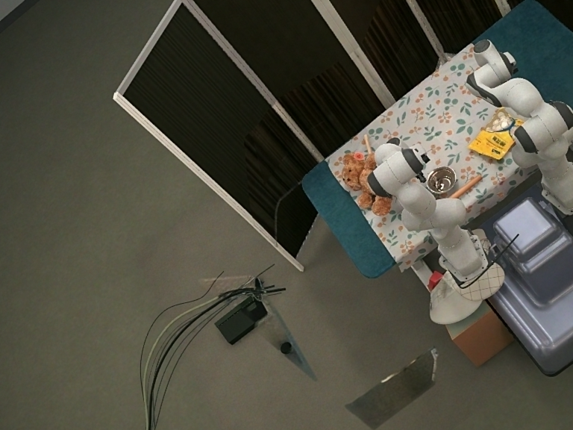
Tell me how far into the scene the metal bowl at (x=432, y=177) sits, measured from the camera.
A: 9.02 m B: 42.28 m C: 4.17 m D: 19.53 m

C

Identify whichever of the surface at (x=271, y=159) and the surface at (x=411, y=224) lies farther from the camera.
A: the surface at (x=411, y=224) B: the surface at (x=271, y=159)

B

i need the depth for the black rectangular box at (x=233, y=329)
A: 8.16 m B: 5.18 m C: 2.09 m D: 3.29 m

B

